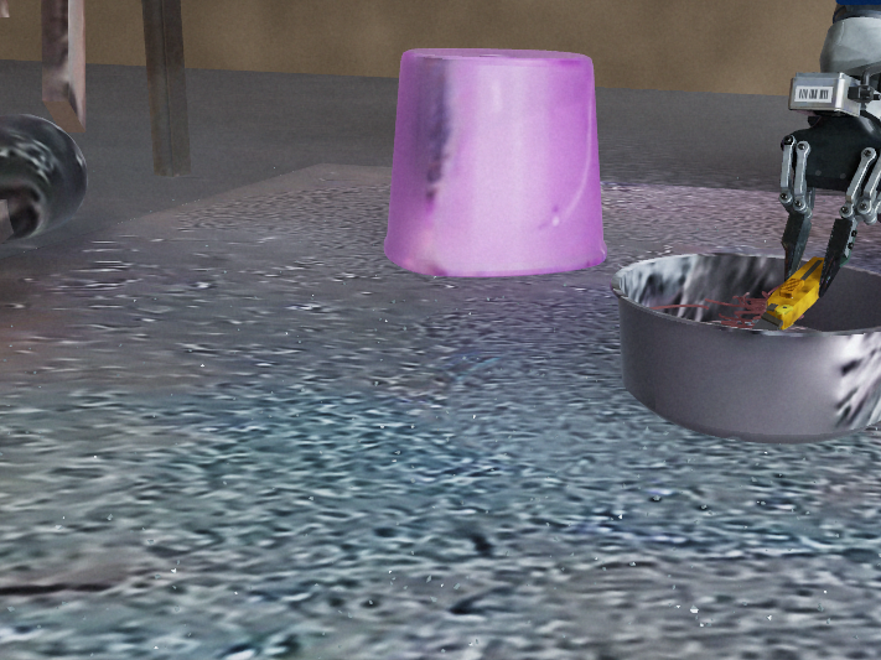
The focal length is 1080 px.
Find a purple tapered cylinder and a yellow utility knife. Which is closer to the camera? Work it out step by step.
Purple tapered cylinder: pixel (524, 166), depth ≈ 115.2 cm
Yellow utility knife: pixel (802, 297), depth ≈ 77.6 cm
Depths: 77.6 < 115.2
Closer: yellow utility knife
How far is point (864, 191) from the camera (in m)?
0.793
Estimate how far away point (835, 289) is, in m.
0.884
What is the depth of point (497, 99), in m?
1.131
